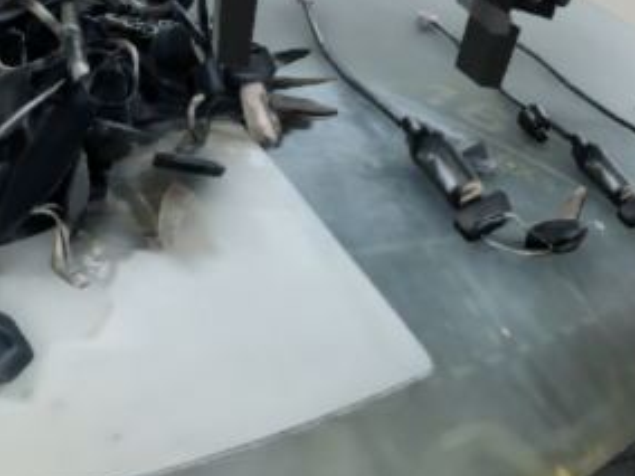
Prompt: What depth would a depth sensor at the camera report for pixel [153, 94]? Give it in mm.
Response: 234 mm

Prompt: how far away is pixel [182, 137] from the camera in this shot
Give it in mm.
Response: 208 mm

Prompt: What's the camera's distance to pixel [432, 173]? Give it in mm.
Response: 230 mm

